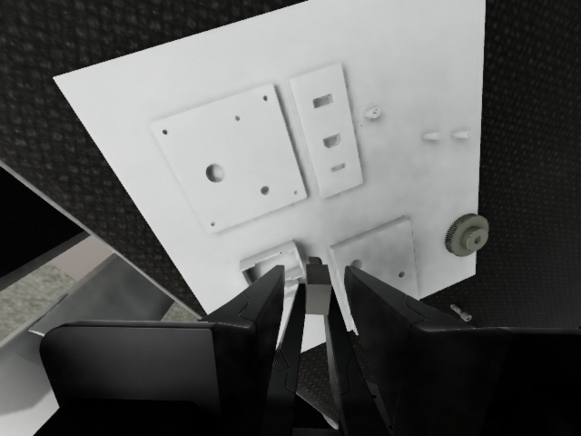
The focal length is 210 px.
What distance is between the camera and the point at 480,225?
29.1 cm

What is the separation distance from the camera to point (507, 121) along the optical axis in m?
0.264

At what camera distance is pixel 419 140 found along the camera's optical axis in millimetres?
240

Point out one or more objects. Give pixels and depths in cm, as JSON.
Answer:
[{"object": "large grey gear", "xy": [460, 232], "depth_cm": 28.7}]

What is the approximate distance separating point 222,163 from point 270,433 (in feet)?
0.611

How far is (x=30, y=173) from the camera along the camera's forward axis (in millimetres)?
182

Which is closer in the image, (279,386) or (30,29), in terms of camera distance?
(279,386)

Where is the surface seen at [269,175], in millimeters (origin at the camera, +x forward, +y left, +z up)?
(209, 21, 42)

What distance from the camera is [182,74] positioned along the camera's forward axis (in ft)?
0.573

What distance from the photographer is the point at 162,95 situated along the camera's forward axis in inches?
6.95

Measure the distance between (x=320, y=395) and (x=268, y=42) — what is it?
50.4cm

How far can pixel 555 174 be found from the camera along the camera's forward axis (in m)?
0.312

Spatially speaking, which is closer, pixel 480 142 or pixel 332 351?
pixel 332 351

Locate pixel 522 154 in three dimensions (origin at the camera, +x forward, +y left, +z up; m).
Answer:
(0.287, -0.314, 0.085)

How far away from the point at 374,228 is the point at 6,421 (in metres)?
0.466

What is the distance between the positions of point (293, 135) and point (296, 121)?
0.044 feet

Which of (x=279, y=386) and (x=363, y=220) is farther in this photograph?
(x=363, y=220)

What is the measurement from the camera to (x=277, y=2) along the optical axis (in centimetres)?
17.8
